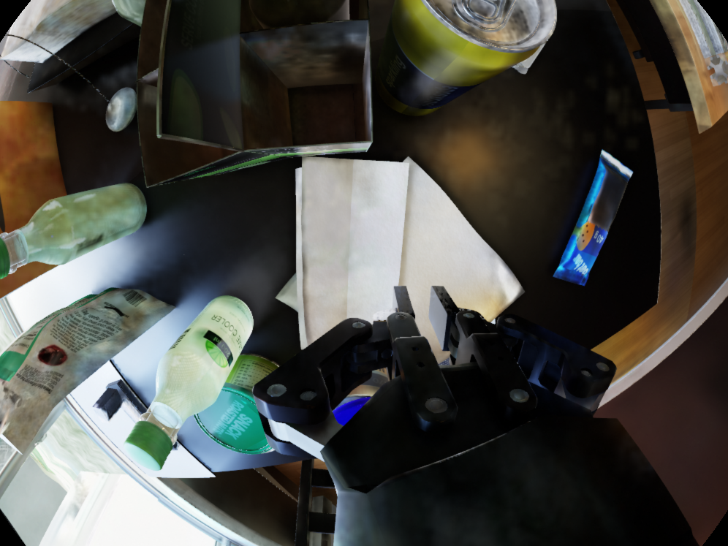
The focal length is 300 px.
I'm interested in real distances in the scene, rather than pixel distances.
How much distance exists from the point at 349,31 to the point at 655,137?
5.580 feet

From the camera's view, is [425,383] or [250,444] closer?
[425,383]

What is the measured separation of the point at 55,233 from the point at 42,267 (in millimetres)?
124

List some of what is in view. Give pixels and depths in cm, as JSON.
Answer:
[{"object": "green capped bottle", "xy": [55, 232], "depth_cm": 11.6}, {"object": "blue snack packet", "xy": [611, 188], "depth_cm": 21.0}, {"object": "drink carrier", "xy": [229, 118], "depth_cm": 9.3}]

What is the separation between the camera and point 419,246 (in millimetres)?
240

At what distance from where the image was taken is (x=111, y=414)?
26.1 centimetres

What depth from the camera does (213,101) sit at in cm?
7.9

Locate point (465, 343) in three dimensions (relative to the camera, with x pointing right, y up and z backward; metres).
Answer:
(0.040, -0.028, -0.111)

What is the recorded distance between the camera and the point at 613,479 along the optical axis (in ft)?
0.082

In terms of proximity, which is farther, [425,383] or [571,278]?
[571,278]

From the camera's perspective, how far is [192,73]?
6.3cm

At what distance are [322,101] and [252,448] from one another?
1.010 ft

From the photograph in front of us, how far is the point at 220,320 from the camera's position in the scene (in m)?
0.210

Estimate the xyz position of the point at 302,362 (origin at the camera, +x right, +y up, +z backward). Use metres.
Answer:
(-0.021, -0.030, -0.096)

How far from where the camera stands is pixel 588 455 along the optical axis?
30 mm

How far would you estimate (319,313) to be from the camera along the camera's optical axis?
0.229m

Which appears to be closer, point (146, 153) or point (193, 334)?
point (146, 153)

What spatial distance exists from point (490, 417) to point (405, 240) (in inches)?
7.01
